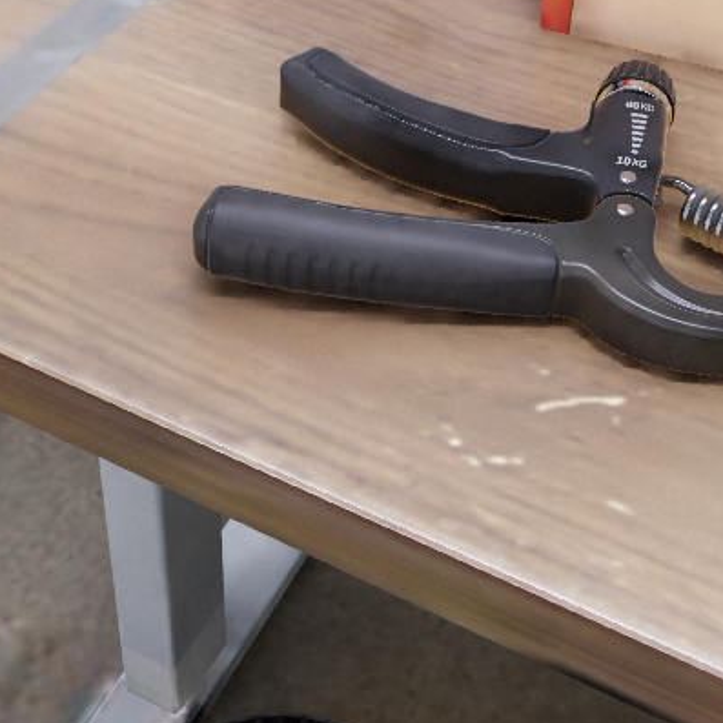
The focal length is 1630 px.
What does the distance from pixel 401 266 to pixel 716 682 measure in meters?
0.119

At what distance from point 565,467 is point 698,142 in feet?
0.419

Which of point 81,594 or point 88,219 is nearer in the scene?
point 88,219

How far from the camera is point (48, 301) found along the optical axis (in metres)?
0.402

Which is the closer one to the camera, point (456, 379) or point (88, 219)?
point (456, 379)

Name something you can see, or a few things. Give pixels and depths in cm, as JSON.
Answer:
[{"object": "black grip strengthener", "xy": [476, 268], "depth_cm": 38.8}]

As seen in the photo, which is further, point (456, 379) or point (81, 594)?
point (81, 594)

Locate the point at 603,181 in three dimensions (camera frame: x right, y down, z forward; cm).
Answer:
(6.0, -4.5, 40.9)

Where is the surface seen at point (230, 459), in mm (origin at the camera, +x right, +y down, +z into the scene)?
(-30, 22, 371)

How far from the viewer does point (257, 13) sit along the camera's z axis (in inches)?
19.36

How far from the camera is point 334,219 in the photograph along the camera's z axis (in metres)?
0.390

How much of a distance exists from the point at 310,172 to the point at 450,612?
134 millimetres

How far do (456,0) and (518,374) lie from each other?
0.158 metres

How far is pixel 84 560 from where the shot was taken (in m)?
1.418

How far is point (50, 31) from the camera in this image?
48.2 cm

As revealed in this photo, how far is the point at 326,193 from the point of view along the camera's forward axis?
43.4 centimetres

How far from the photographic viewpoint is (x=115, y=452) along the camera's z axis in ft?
1.292

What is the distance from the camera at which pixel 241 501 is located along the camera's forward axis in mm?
380
